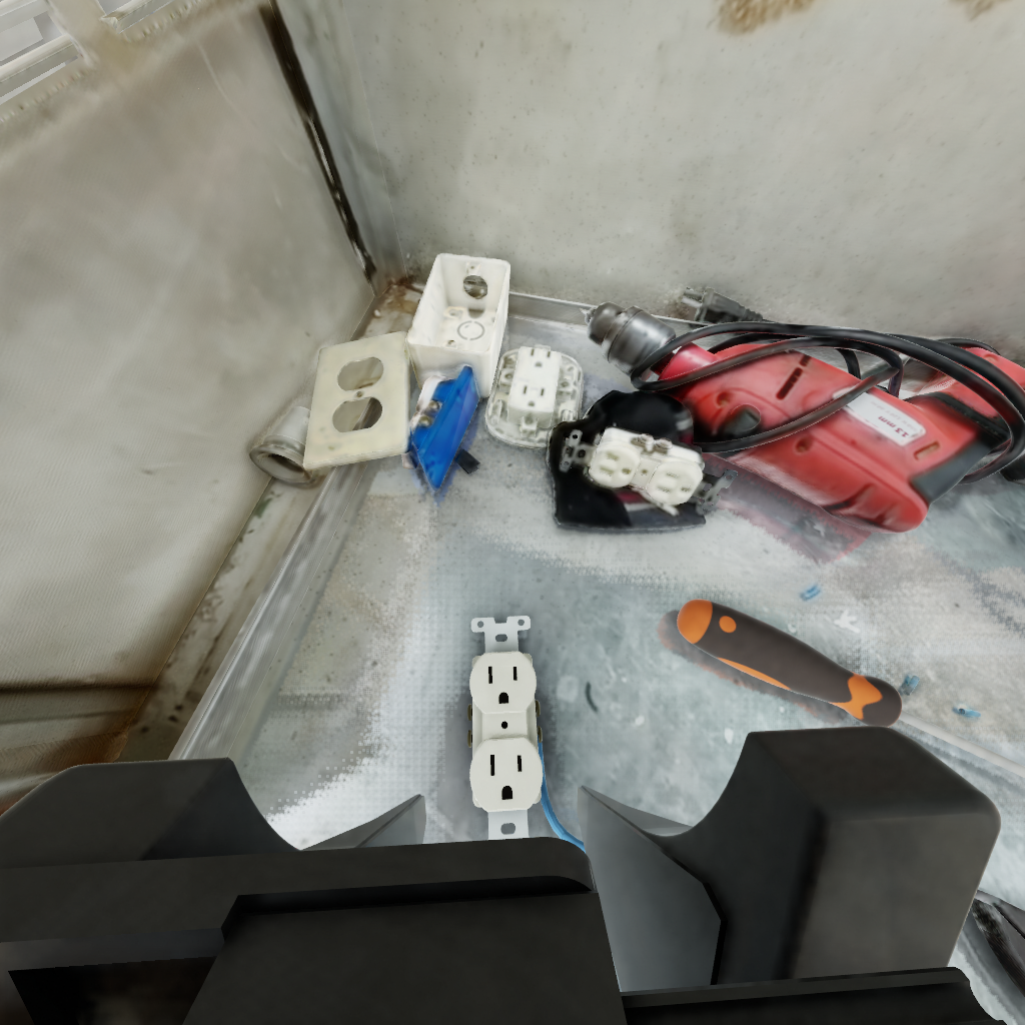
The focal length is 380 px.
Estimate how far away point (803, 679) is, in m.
0.199
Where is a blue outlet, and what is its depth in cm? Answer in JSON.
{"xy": [442, 402], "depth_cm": 26.0}
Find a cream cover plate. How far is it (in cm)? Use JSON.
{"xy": [363, 444], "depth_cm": 24.9}
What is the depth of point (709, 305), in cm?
29.8
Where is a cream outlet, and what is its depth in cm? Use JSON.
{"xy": [645, 472], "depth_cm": 25.0}
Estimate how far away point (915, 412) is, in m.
0.237
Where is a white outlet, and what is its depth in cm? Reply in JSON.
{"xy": [544, 399], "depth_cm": 28.0}
